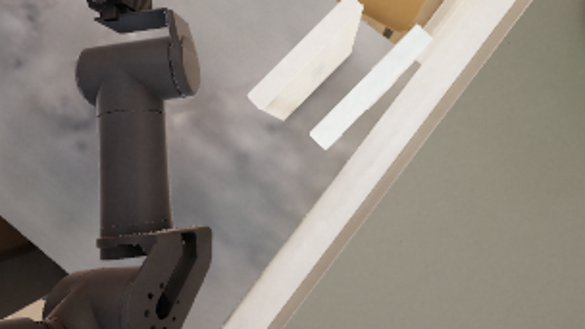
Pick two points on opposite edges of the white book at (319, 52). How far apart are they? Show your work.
Physical size ~ 14.6 cm
Opposite edges: (263, 109), (361, 11)
Apparent size = sqrt((361 - 263)**2 + (109 - 11)**2) = 139 px
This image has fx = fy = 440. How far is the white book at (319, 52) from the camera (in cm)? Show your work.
Depth = focal length * physical size / apparent size = 440 * 14.6 / 139 = 46.2 cm
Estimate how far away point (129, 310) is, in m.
0.375
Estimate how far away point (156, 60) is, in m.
0.479
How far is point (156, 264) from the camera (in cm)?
41.0
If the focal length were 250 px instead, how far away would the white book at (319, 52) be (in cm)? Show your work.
Depth = focal length * physical size / apparent size = 250 * 14.6 / 139 = 26.3 cm
